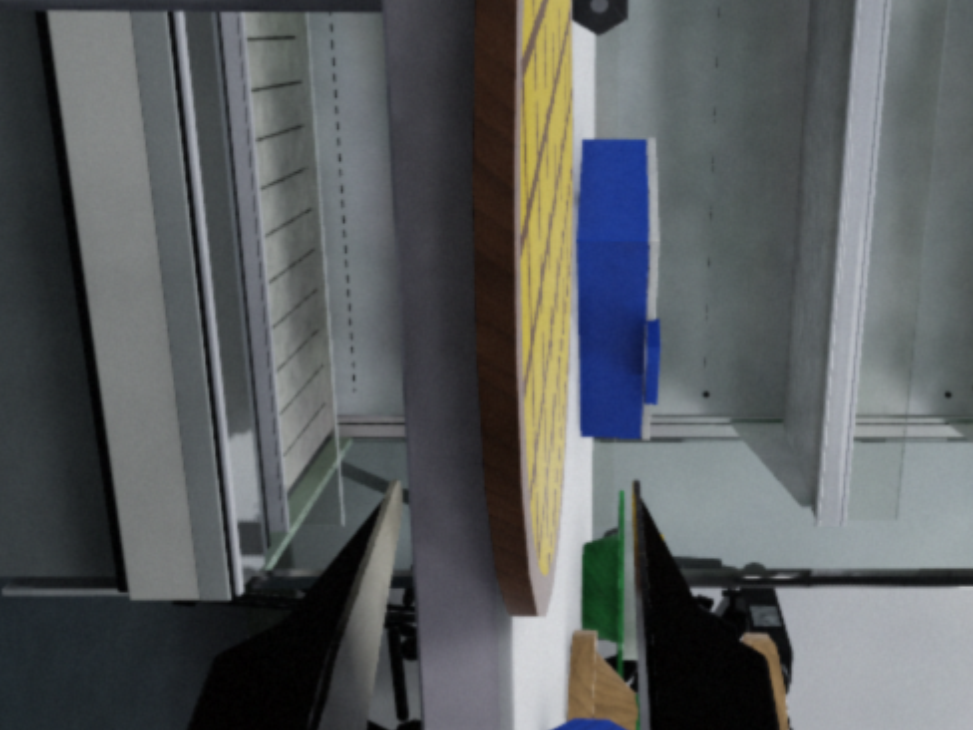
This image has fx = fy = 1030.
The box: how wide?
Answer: 33 millimetres
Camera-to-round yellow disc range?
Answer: 142 millimetres
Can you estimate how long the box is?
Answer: 143 millimetres
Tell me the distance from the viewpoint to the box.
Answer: 479 millimetres
